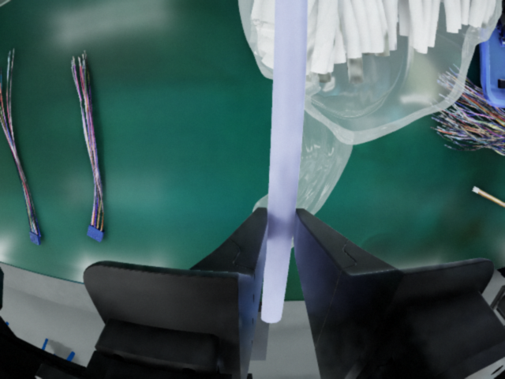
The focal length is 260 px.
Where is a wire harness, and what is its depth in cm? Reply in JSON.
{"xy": [497, 142], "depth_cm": 21.6}
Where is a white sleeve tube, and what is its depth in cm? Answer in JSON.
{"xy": [292, 121], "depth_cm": 8.6}
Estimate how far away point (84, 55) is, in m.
0.201
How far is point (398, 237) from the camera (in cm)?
28.2
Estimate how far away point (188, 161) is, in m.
0.247
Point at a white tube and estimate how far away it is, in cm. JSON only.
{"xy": [362, 30], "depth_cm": 15.0}
